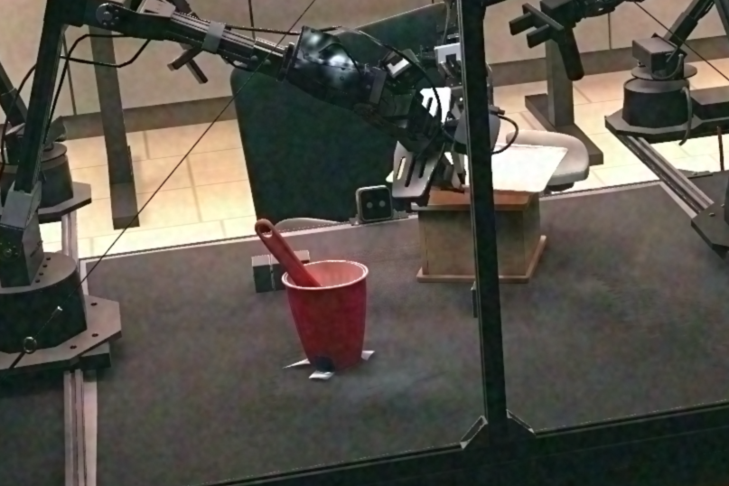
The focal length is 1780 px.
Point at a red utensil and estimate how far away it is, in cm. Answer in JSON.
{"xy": [303, 274], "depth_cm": 203.0}
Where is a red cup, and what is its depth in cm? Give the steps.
Pixel: (331, 347)
Opposite edges: (324, 261), (332, 375)
Size in the image = √((332 − 324)² + (375 − 261)²) = 114 px
Actual size ≈ 13.5 cm
Depth = focal length × actual size / size in the image = 1780 × 13.5 / 114 = 210.8 cm
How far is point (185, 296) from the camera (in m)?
2.286
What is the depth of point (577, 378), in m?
1.979
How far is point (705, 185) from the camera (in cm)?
255.2
